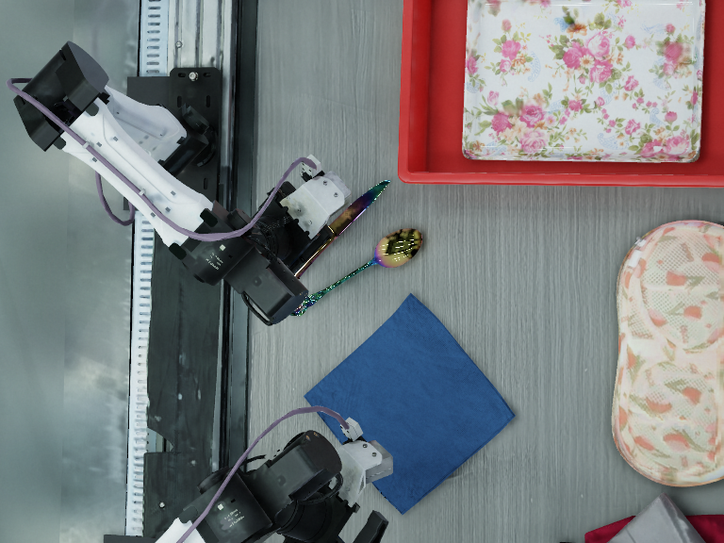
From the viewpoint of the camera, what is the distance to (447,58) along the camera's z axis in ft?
7.623

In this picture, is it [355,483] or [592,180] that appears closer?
[355,483]

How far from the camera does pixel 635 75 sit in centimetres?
225.3

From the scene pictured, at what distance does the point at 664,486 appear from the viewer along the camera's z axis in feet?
7.320

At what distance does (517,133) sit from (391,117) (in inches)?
6.58

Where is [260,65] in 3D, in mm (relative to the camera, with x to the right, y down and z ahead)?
(-133, -271, 2396)

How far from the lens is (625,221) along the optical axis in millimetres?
2257

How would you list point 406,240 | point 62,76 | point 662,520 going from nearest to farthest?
point 62,76 → point 662,520 → point 406,240

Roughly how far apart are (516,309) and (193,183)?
0.460m

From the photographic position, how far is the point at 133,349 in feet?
7.971

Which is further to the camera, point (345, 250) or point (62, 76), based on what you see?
point (345, 250)

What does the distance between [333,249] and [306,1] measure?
0.327m

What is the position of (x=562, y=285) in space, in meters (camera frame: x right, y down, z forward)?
(0.250, 0.017, 2.275)

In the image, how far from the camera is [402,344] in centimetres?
232.7

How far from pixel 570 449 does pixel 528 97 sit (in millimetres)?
442

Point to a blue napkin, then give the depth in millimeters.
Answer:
(422, 411), 2316 millimeters

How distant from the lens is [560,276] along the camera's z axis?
2.276 meters

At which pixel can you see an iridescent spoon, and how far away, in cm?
(398, 247), 233.3 cm

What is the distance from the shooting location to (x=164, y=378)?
2410 millimetres
